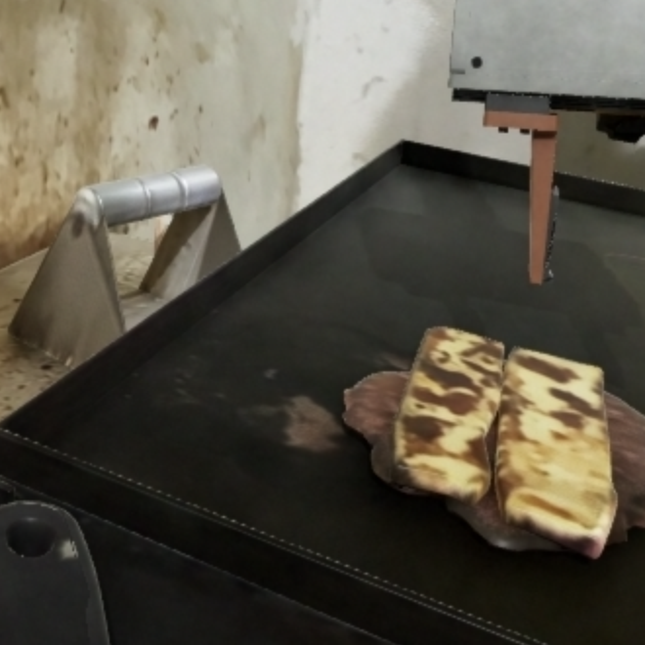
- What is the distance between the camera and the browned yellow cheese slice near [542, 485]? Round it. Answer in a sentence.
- I'd estimate 34 centimeters.
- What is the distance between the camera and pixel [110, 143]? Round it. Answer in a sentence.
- I'd estimate 81 centimeters.
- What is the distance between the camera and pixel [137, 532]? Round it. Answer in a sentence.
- I'd estimate 30 centimeters.
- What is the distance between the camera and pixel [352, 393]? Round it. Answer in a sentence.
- I'd estimate 39 centimeters.
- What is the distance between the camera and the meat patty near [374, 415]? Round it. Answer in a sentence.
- I'd estimate 38 centimeters.
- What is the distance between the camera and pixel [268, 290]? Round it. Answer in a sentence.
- I'd estimate 51 centimeters.
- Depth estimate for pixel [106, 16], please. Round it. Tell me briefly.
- About 75 centimeters from the camera.
